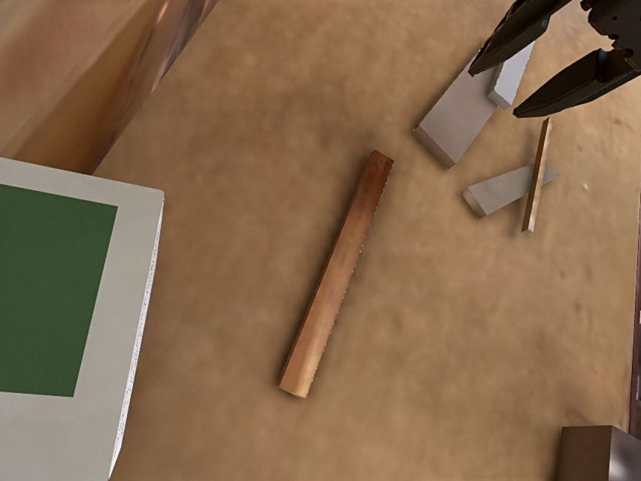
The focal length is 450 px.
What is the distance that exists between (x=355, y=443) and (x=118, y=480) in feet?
0.393

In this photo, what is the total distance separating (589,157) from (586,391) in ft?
0.660

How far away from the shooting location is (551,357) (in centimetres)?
31.4

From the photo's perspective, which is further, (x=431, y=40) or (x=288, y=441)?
(x=431, y=40)

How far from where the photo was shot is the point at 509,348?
304mm

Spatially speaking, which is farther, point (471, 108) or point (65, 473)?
point (471, 108)

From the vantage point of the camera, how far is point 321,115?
0.310 metres

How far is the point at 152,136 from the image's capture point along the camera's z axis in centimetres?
26.0

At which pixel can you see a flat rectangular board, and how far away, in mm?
(444,130), 333 mm

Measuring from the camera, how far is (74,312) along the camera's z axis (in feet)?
0.382

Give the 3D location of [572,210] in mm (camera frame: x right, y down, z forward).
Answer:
(202, -24, 370)

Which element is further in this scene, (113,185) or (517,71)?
(517,71)

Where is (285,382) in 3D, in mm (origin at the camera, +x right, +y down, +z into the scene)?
(-18, 74, 234)

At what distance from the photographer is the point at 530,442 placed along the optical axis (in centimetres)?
28.6

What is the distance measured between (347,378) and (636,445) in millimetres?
174

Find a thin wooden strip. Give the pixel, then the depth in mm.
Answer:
(340, 267), 267 mm

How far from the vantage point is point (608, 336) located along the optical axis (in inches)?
13.36

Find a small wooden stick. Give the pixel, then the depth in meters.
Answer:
[532,205], 0.334 meters

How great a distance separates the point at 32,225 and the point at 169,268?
12.2 cm

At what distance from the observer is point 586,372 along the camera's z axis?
0.321m
